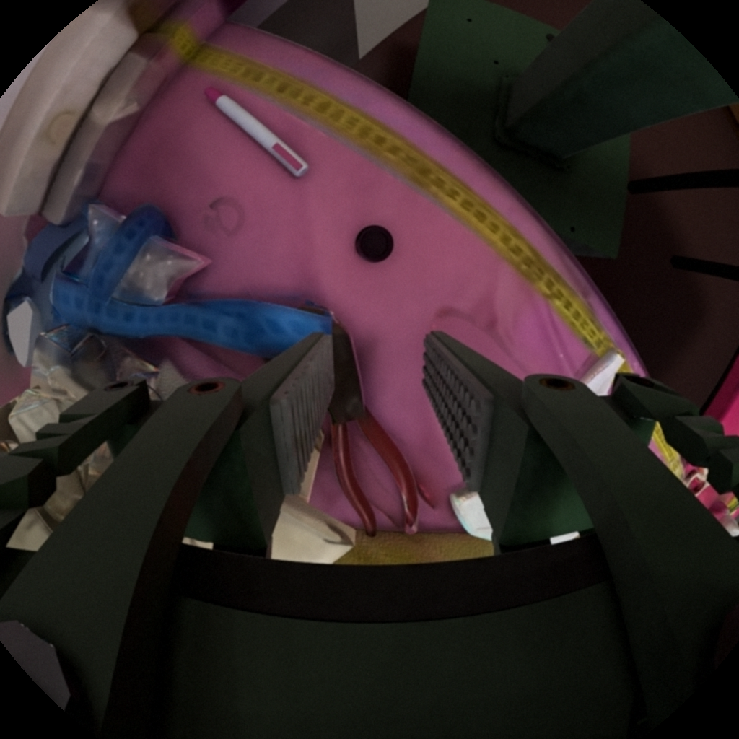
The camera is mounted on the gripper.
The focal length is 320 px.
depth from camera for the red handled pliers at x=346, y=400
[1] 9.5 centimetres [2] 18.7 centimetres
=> [2] 18.7 centimetres
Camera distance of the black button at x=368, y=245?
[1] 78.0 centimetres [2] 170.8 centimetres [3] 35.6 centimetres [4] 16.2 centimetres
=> [4] 16.2 centimetres
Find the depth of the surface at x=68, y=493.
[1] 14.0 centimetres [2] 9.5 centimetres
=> [2] 9.5 centimetres
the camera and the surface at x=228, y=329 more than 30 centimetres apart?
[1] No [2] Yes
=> [1] No
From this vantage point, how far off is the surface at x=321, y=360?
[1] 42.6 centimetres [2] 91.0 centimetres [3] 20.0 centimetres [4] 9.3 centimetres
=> [4] 9.3 centimetres
